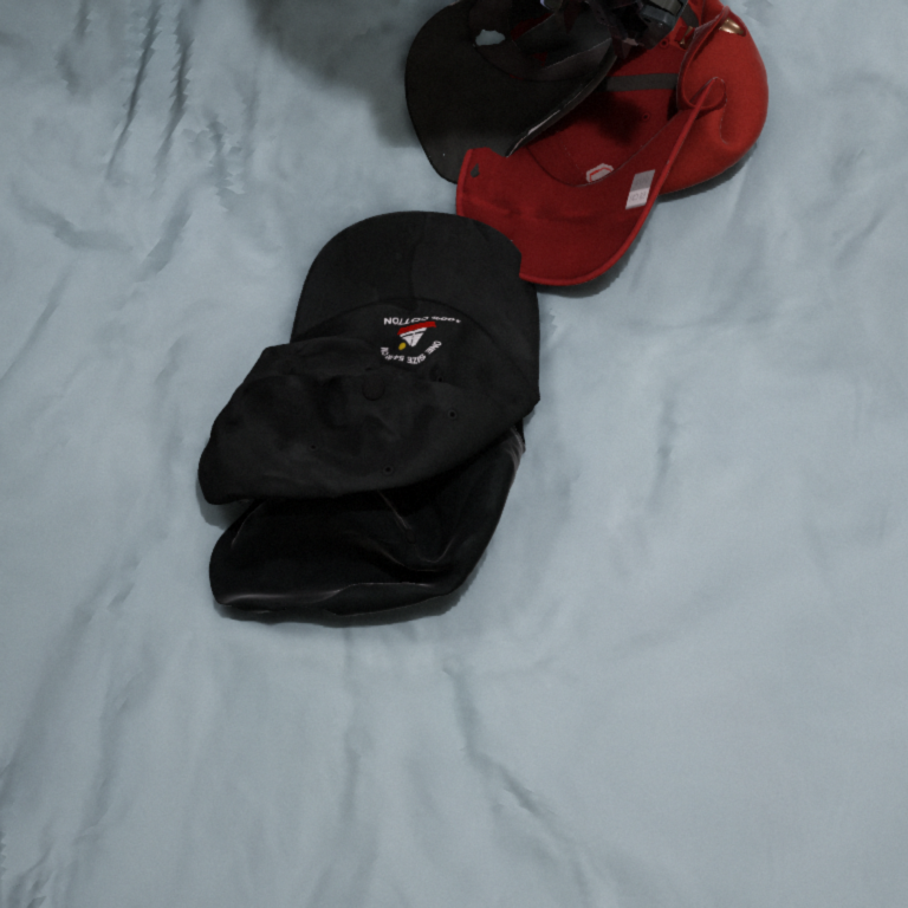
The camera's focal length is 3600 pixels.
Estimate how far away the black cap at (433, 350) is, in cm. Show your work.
True size ≈ 20.3 cm
Opposite edges: (256, 360), (540, 345)
Size in pixels = √((540 - 256)² + (360 - 345)²) = 284 px
Distance = focal length × true size / size in pixels = 3600 × 20.3 / 284 = 257.3 cm
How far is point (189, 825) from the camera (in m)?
2.327
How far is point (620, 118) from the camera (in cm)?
252.8
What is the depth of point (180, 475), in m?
2.404
